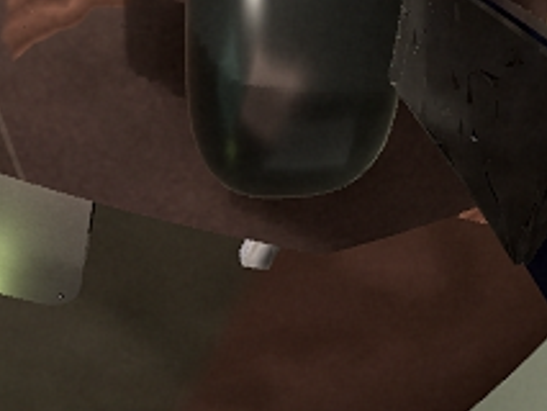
Compute the depth of pixel (435, 265) in camera coordinates. (Unit: metres)
1.469

Estimate how far from the lens the black computer mouse seen at (288, 101) is. (Unit: metres)
0.109

Can you measure the black computer mouse seen at (288, 101) to pixel (278, 170)? (Unit: metres)
0.022

How far is it from pixel (150, 381) over to pixel (342, 294)? (Unit: metres)
0.787

